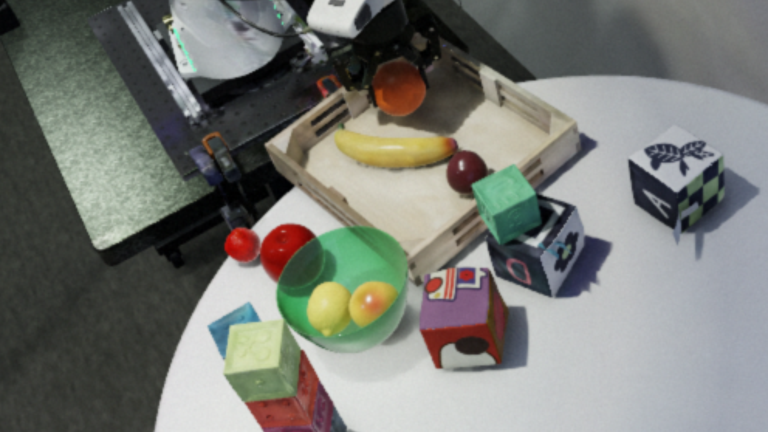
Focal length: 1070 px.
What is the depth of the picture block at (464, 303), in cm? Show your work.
Physical size ≈ 11.1 cm
Edges: (464, 266), (464, 366)
Apparent size = 366 − 266 = 100 px
Depth = focal length × physical size / apparent size = 1070 × 11.1 / 100 = 118.8 cm
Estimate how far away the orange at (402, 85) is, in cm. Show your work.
Physical size ≈ 6.5 cm
Edges: (376, 99), (420, 77)
Apparent size = √((420 − 376)² + (99 − 77)²) = 49 px
Depth = focal length × physical size / apparent size = 1070 × 6.5 / 49 = 141.9 cm
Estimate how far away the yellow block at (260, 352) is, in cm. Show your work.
Physical size ≈ 7.4 cm
Edges: (257, 322), (265, 399)
Apparent size = √((265 − 257)² + (399 − 322)²) = 77 px
Depth = focal length × physical size / apparent size = 1070 × 7.4 / 77 = 102.8 cm
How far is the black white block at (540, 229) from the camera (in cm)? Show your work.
Physical size ≈ 11.0 cm
Edges: (512, 281), (558, 200)
Apparent size = √((558 − 512)² + (281 − 200)²) = 93 px
Depth = focal length × physical size / apparent size = 1070 × 11.0 / 93 = 126.6 cm
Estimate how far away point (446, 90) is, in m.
1.467
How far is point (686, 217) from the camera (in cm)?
122.1
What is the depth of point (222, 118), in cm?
156.1
